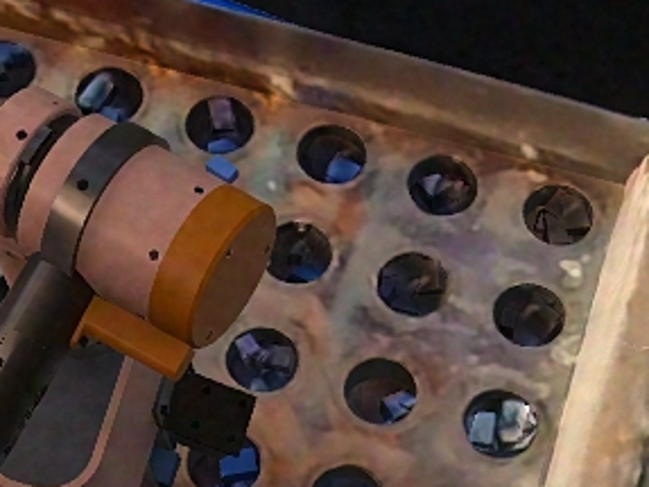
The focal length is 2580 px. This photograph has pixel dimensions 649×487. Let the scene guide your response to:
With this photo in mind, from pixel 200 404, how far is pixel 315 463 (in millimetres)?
127

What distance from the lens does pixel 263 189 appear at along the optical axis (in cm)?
123.9

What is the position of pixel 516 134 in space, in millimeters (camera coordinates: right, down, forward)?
(92, -52, 1241)

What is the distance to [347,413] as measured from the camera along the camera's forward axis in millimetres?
1181

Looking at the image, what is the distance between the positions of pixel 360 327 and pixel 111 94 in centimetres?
17.9

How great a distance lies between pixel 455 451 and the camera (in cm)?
117.2

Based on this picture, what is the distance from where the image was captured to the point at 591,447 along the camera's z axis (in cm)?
113.8

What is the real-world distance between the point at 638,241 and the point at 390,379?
132mm

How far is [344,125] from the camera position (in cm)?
125.7

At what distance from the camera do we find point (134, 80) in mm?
1275

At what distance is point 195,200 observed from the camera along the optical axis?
836 mm

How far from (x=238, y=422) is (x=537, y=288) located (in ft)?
0.708

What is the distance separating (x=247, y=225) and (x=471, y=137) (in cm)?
42.7

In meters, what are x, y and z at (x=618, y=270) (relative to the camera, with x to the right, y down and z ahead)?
(0.135, 0.012, 1.193)

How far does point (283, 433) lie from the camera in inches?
46.28

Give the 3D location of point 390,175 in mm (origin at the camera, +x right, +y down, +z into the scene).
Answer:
(32, -33, 1243)

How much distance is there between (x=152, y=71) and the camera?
127.2 cm
